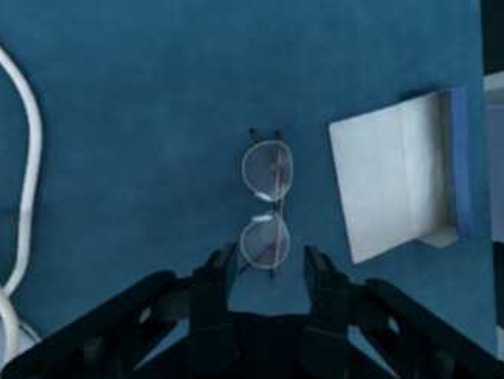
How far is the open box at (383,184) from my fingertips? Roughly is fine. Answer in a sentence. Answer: Distance is 17 centimeters.
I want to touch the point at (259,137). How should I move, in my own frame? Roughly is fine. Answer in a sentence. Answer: Head 1 centimeter to the left, 8 centimeters up and 8 centimeters forward.
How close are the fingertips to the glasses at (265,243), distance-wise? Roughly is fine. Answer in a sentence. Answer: It's 7 centimeters.
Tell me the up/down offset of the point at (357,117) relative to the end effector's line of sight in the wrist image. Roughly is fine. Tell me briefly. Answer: 10 centimeters up in the tool frame.
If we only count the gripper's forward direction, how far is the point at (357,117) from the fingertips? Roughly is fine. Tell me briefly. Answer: Roughly 10 centimeters.
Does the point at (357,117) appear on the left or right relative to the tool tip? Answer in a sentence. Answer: For the point at (357,117), it's right.
